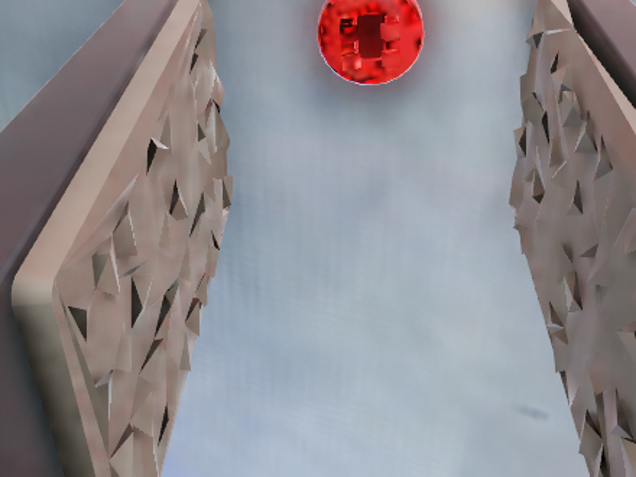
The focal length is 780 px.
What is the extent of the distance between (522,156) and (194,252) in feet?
0.111

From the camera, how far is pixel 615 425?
48mm

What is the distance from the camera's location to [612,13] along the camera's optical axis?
0.063 metres

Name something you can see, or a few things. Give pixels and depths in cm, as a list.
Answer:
- red insert (405,46): 9.6 cm

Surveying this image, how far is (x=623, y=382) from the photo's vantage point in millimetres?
49

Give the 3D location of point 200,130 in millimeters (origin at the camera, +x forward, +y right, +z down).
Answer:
(69, -10, -9)

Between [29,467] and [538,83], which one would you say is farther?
[538,83]

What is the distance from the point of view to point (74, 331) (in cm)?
4.0

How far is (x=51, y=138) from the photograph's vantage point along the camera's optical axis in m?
0.048

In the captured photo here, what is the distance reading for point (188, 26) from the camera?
2.59 inches

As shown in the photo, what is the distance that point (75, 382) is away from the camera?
41 millimetres

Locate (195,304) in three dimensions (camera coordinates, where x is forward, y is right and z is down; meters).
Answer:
(0.066, -0.010, 0.006)

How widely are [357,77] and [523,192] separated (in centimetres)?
3.0

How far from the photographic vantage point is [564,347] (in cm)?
6.2

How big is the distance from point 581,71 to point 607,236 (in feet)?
0.048

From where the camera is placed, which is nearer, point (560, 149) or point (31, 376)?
point (31, 376)
